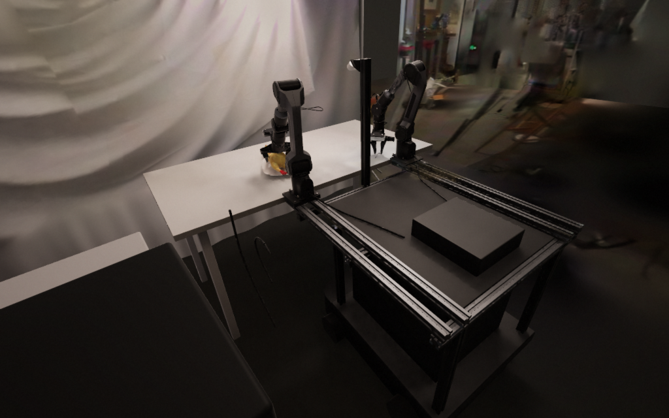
how far away is pixel <345, 305> from the camera in this shot
Report lengths in m. A rough figure will do. Tell me briefly.
Depth: 1.43 metres.
Q: distance between pixel <409, 173> and pixel <394, 217> in m? A rough figure will do. Tell me briefly.
Around 0.39 metres, point to point.
How much distance separates the camera from pixel <455, 257> in m? A rough figure will do. Tell me briefly.
Roughly 0.93 metres from the viewpoint.
What depth does the camera see pixel <132, 275> at in m? A rough figure will do. Tell me briefly.
It's about 0.69 metres away.
When you look at this photo, can you tell me which of the two, pixel <409, 173> or pixel <394, 217>, is positioned farther away from the camera that took it? Tell me briefly.
I'd go with pixel <409, 173>.
how about pixel <202, 174>, is it farther than 3 metres from the camera
Write 1 for yes and 0 for no.
0
